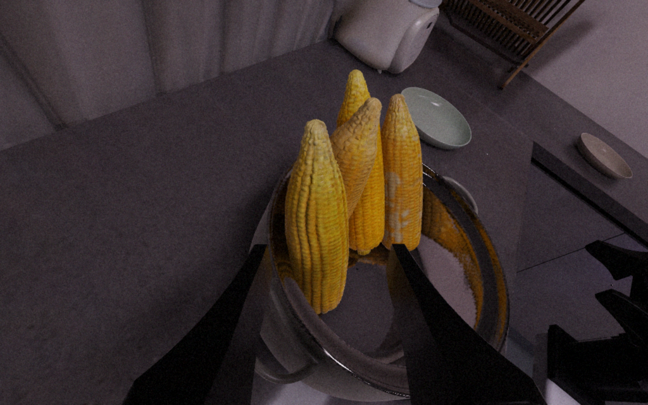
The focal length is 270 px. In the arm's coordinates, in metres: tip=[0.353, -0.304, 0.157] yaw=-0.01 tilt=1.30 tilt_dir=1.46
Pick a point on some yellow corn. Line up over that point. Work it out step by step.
Yellow corn: pixel (326, 254)
Spot straight below the gripper: (292, 296)
Offset right in the picture ≈ 0.021 m
Offset up in the picture ≈ 0.028 m
Picture right, in the arm's axes = (cos(yaw), sin(yaw)) = (cos(-0.01), sin(-0.01)) = (1.000, -0.010)
Picture up, in the arm's axes = (-sin(yaw), cos(yaw)) = (0.010, 1.000)
Move = offset right × picture right + offset up × picture up = 0.021 × (1.000, -0.010) + 0.028 × (0.010, 1.000) = (0.021, 0.028) m
Goal = tip + move = (0.353, -0.304) + (0.021, 0.028) = (0.374, -0.276) m
Distance to move = √(0.021² + 0.028²) = 0.035 m
Lined up to begin with (within 0.02 m)? 0.035 ≥ 0.02, so no
